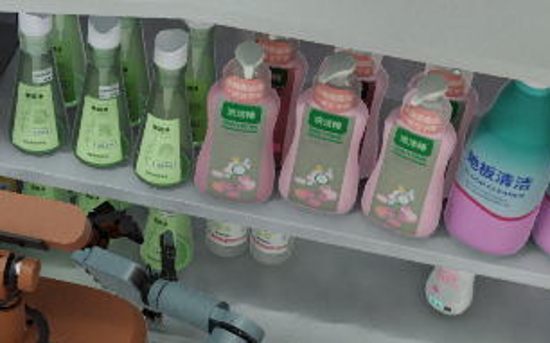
Depth order question: does the point at (49, 193) come after the pink bottle near (229, 164) going away from the camera? True or false? -> true
Please tell me the depth of the floor cleaner near (502, 146) as seen from the camera. -> ~1.54 meters
Say the depth of the point at (9, 239). -> ~1.26 meters
Distance of the point at (248, 92) from the lens? -> ~1.55 meters
depth check: the point at (439, 325) vs the point at (538, 277), which is farther -> the point at (439, 325)
Find the distance between the point at (441, 284) and the camera. -> ~1.93 meters
Let me know the depth of the point at (211, 277). -> ~1.98 meters
